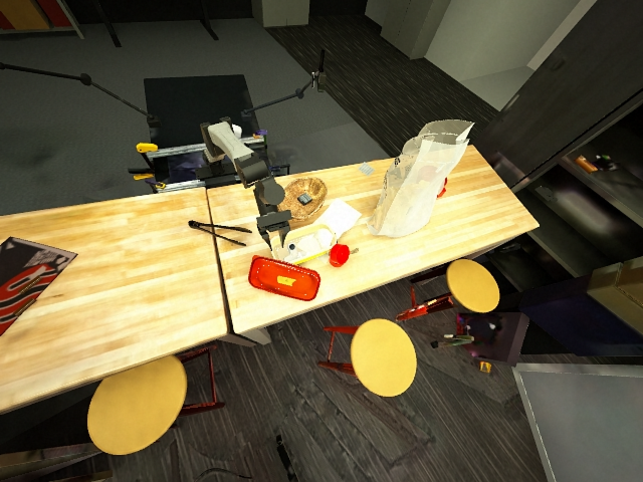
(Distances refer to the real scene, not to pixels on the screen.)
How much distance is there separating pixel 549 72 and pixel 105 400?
7.859ft

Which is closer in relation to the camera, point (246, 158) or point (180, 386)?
point (246, 158)

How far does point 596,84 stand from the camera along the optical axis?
976mm

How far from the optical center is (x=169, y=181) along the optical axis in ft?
3.64

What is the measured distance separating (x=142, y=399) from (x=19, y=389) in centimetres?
34.7

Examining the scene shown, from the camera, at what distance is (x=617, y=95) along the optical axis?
3.089 feet

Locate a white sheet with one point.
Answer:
(340, 215)

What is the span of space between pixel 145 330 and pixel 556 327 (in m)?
2.09

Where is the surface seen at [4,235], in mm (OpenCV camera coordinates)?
(-1025, -18, 700)

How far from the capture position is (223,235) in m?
0.81

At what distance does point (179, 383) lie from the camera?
0.83 m

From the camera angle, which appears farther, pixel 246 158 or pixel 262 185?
pixel 246 158

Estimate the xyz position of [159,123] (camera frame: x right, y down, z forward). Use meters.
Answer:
(-0.937, -0.681, 1.249)

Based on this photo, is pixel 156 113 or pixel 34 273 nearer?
pixel 34 273

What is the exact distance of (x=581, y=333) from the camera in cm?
123.9

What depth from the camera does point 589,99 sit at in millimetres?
1008

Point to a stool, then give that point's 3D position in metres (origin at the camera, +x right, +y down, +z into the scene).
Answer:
(129, 404), at (-0.698, 0.593, 0.785)

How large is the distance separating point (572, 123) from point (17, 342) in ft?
7.52

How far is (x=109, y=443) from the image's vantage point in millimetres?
732
